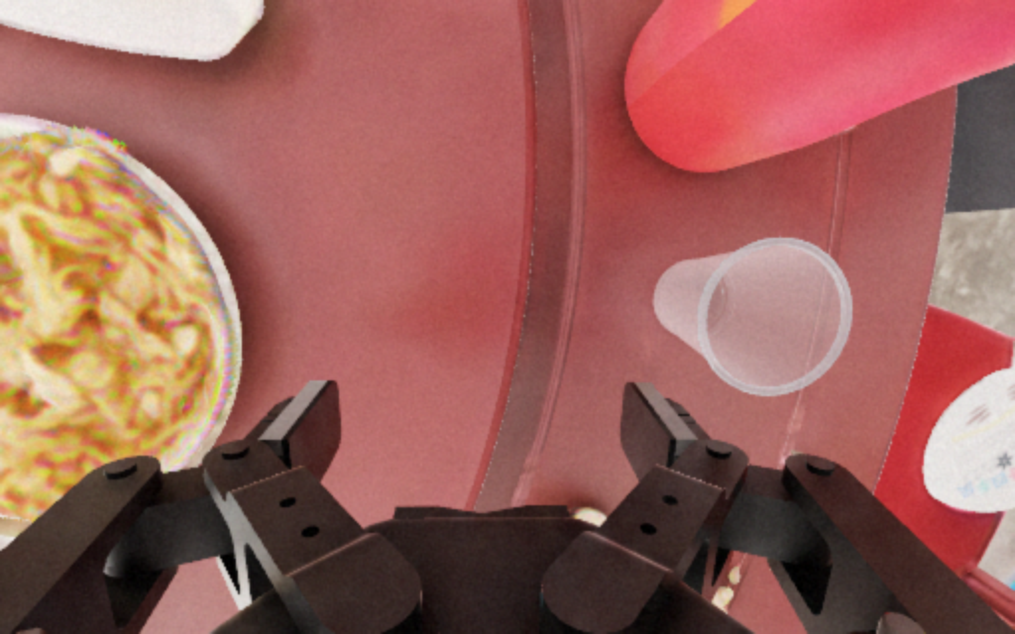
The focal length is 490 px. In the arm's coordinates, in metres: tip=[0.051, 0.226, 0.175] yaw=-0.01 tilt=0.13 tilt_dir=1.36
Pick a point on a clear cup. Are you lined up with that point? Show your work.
Clear cup: at (784, 314)
Spot straight below the gripper: (478, 342)
Gap right in the picture ≈ 0.152 m
Gap up in the picture ≈ 0.018 m
Picture right, in the arm's axes = (cos(yaw), sin(yaw)) = (cos(-0.01), sin(-0.01)) = (1.000, -0.010)
Picture up, in the arm's axes = (-sin(yaw), cos(yaw)) = (0.010, 1.000)
Move = gap right × picture right + gap up × picture up = 0.152 × (1.000, -0.010) + 0.018 × (0.010, 1.000) = (0.152, 0.016) m
Goal = tip + move = (0.051, 0.226) + (0.152, 0.016) = (0.203, 0.242) m
Distance to move = √(0.152² + 0.016²) = 0.153 m
Lined up (within 0.02 m)? 0.153 ≥ 0.02, so no
